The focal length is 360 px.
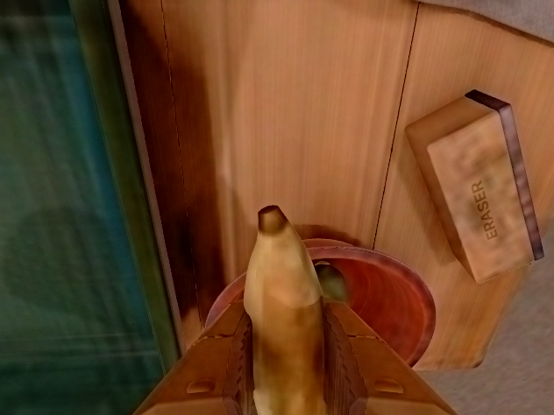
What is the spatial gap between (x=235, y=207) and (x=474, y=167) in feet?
0.531

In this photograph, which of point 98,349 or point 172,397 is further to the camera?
point 98,349

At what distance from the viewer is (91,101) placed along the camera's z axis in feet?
0.729

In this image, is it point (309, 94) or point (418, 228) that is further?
point (418, 228)

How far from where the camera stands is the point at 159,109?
23.1cm

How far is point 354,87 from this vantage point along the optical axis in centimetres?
23.1

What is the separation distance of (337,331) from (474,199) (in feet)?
0.525

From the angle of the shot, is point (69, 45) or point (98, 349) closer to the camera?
point (69, 45)

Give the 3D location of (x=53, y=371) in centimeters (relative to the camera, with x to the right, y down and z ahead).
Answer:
(-20.0, 14.7, 32.3)

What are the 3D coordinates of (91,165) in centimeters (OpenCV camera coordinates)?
(-12.4, -2.8, 24.3)

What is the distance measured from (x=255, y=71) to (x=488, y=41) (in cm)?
14.5

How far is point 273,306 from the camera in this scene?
128 millimetres

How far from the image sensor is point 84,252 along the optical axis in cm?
27.7

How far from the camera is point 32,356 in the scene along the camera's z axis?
0.330 m

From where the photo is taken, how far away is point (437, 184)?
0.230 m

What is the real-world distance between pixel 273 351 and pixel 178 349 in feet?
0.419

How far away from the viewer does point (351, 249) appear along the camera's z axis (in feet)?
0.721

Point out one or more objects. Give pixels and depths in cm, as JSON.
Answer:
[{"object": "eraser", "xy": [496, 236], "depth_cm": 24.9}]
